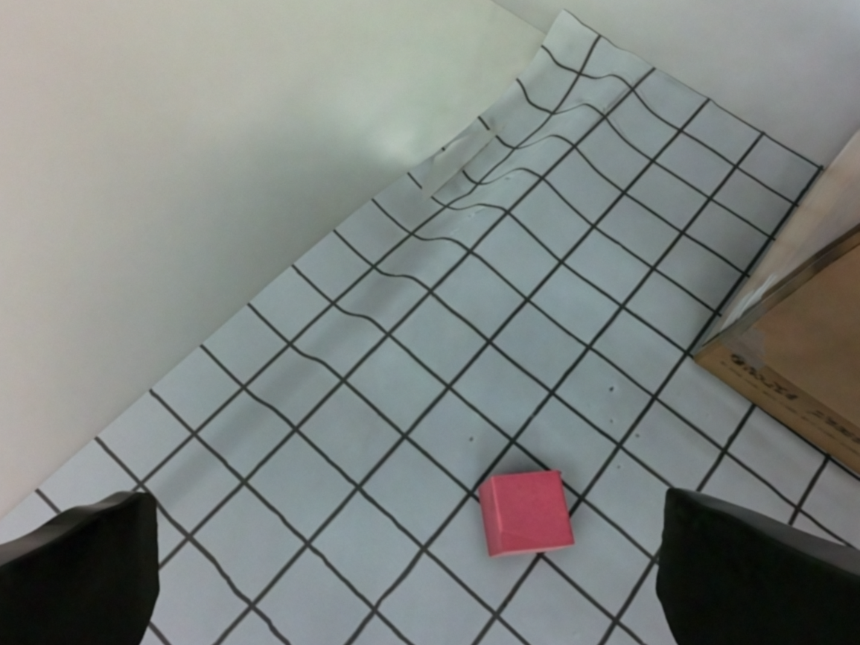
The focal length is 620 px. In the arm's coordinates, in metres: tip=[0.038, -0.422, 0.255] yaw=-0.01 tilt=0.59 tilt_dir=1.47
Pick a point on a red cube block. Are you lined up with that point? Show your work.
Red cube block: at (525, 521)
Spot straight below the gripper: (365, 588)
Gap right in the image ≈ 0.077 m
Gap up in the image ≈ 0.029 m
Image right, in the arm's axes = (cos(yaw), sin(yaw)) = (cos(-0.01), sin(-0.01)) = (1.000, -0.010)
Image up, in the arm's axes = (-sin(yaw), cos(yaw)) = (0.010, 1.000)
Move = gap right × image right + gap up × image up = 0.077 × (1.000, -0.010) + 0.029 × (0.010, 1.000) = (0.077, 0.028) m
Goal = tip + move = (0.038, -0.422) + (0.077, 0.028) = (0.115, -0.394) m
Length of the move = √(0.077² + 0.028²) = 0.082 m
Lined up (within 0.02 m)? 0.082 ≥ 0.02, so no
